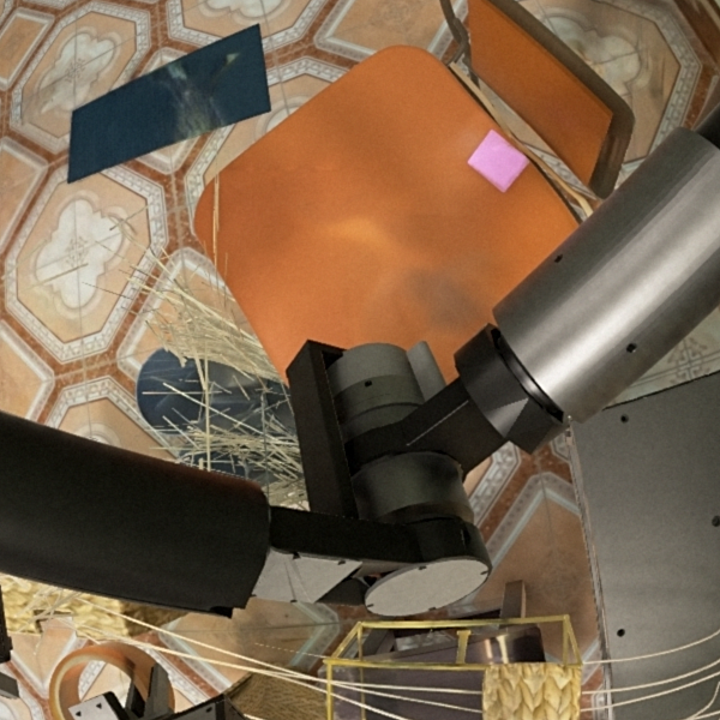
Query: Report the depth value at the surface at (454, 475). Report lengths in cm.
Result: 26.4
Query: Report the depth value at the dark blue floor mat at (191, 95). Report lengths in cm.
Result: 125.3
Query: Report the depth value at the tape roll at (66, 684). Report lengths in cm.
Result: 36.9
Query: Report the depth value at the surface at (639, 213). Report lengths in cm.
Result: 20.2
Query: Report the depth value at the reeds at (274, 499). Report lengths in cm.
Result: 79.2
